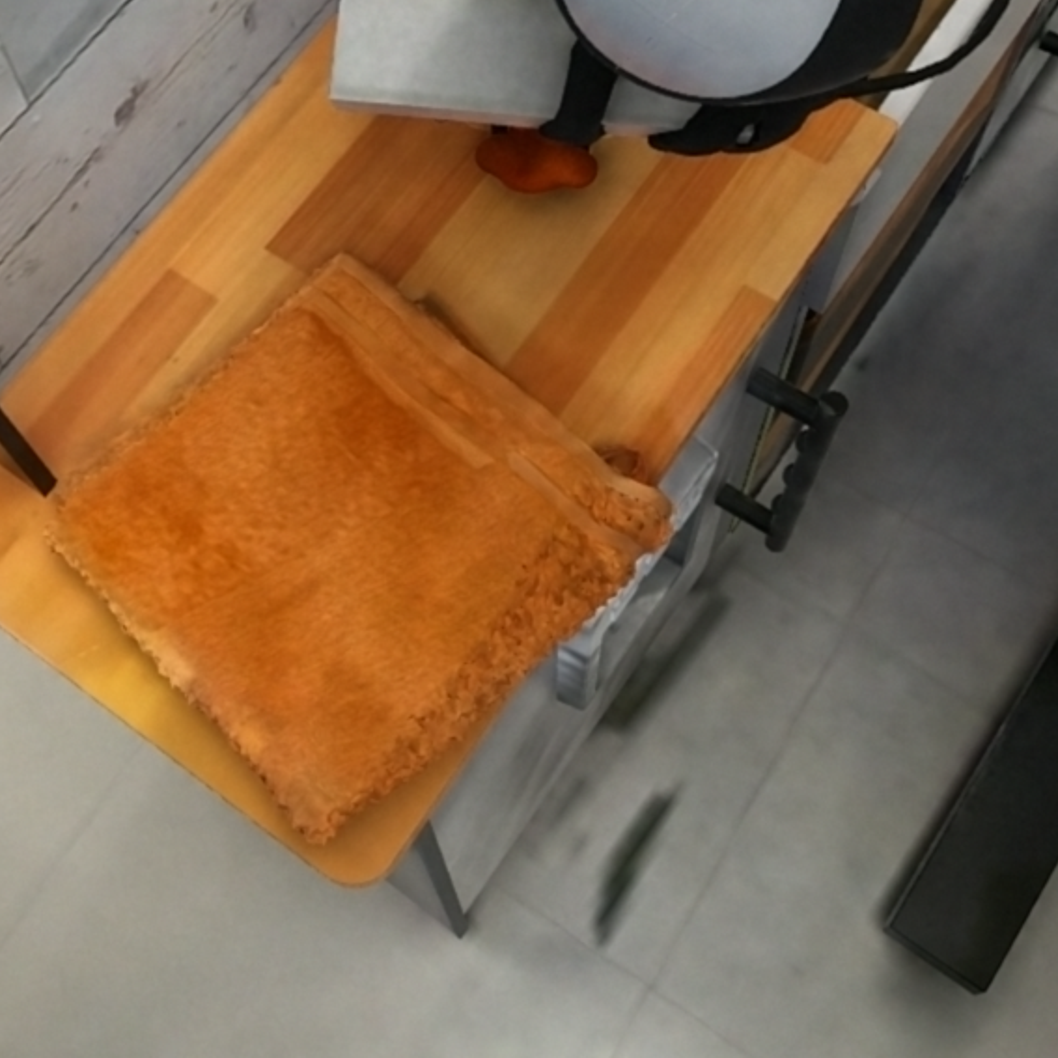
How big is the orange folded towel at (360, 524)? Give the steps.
Physical span: about 17.6 cm
Edge pixels: (174, 688), (517, 386)
Apparent span = sqrt((517 - 174)^2 + (688 - 386)^2) = 457 px
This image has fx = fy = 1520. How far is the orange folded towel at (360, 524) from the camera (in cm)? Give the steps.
Depth = focal length * physical span / apparent span = 1520 * 17.6 / 457 = 58.5 cm
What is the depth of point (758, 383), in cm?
78.3
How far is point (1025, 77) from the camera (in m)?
1.182
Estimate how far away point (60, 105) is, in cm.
59.0
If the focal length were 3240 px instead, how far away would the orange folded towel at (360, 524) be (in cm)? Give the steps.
Depth = focal length * physical span / apparent span = 3240 * 17.6 / 457 = 124.8 cm
